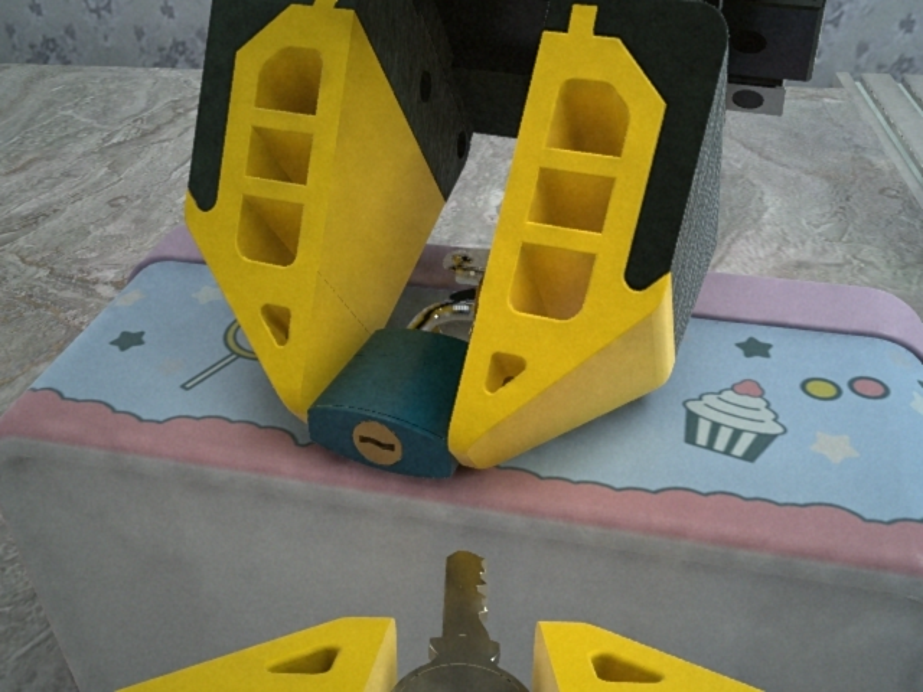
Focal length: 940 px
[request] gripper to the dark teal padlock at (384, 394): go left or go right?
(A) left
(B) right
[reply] A
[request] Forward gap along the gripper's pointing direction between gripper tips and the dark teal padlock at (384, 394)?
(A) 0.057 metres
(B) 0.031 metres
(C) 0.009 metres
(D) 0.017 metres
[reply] A
